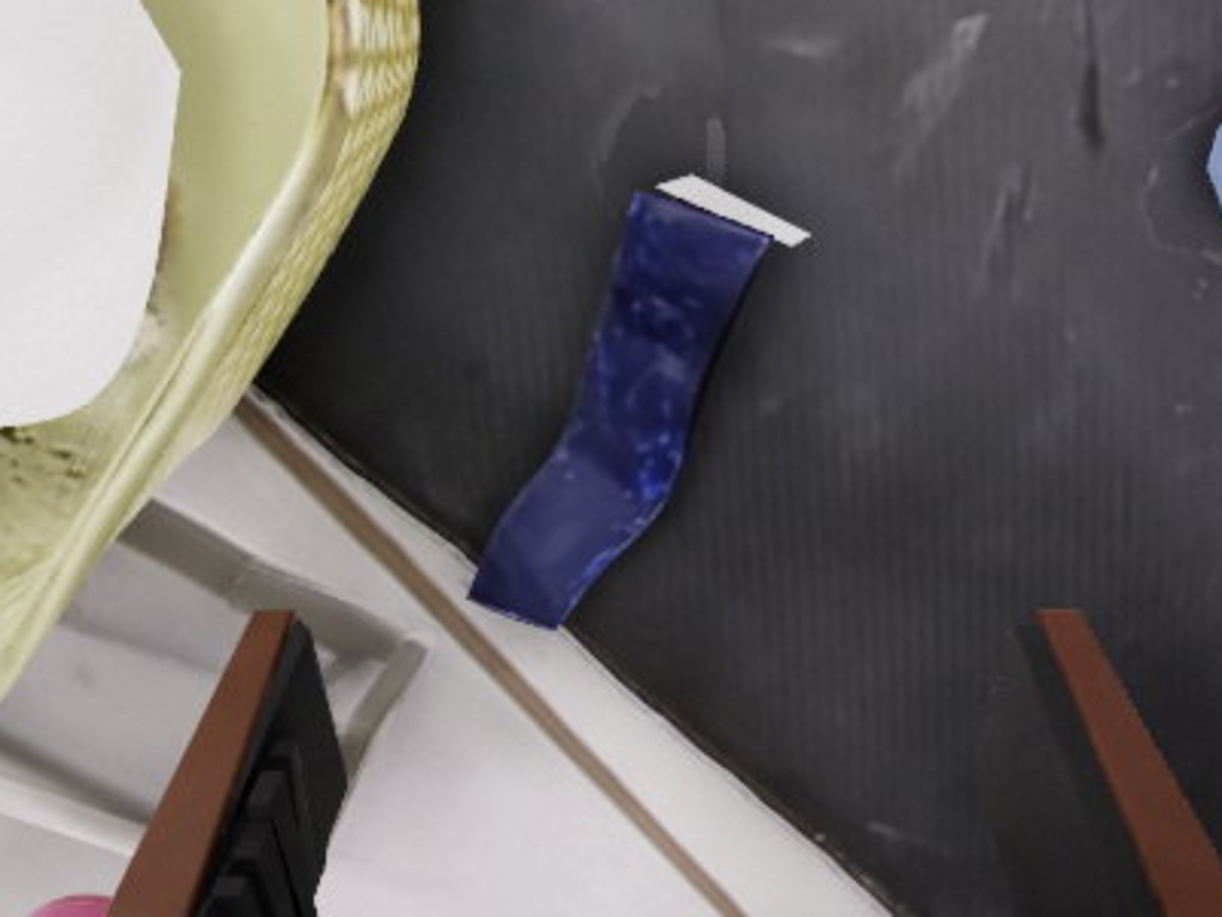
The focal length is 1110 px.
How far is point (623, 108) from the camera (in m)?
0.177
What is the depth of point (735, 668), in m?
0.200
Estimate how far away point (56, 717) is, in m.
0.177
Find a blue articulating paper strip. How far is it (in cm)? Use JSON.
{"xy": [620, 461], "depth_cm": 18.5}
